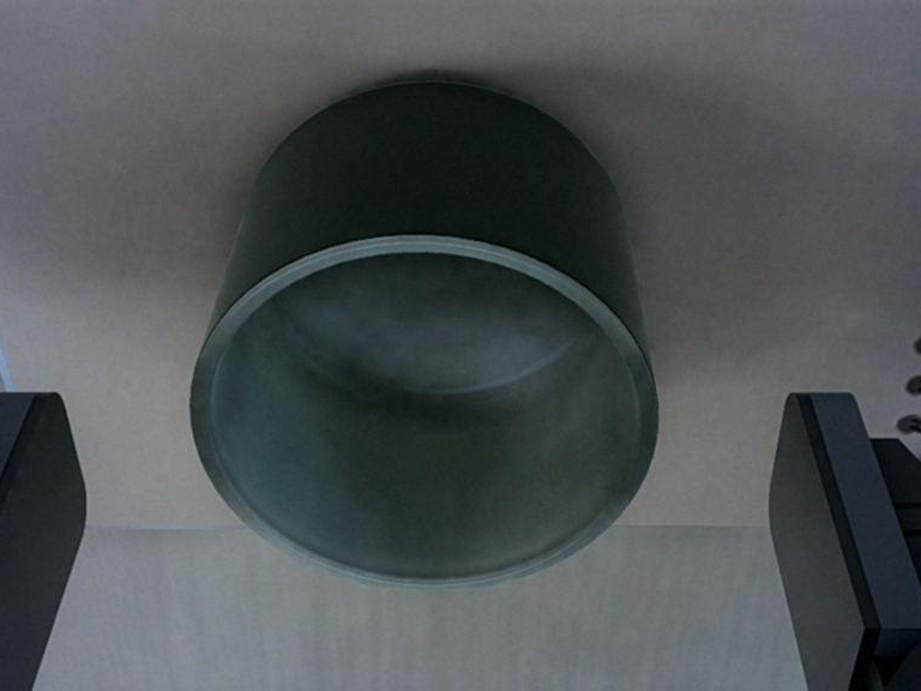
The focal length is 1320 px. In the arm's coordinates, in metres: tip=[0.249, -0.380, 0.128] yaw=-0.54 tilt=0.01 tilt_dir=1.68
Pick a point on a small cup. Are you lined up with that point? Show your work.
Small cup: at (380, 316)
Spot straight below the gripper: (436, 280)
Offset right in the image ≈ -0.008 m
Offset up in the image ≈ -0.006 m
Image right, in the arm's axes = (cos(yaw), sin(yaw)) = (cos(-0.54), sin(-0.54)) = (0.858, -0.514)
Image up, in the arm's axes = (-sin(yaw), cos(yaw)) = (0.514, 0.858)
Move = offset right * image right + offset up * image up = -0.008 * (0.858, -0.514) + (-0.006) * (0.514, 0.858) = (-0.010, -0.001) m
Target = tip + move = (0.249, -0.380) + (-0.010, -0.001) = (0.239, -0.381) m
Distance to move = sqrt((-0.010)^2 + (-0.001)^2) = 0.010 m
Lined up (within 0.02 m)? 0.010 < 0.02, so yes
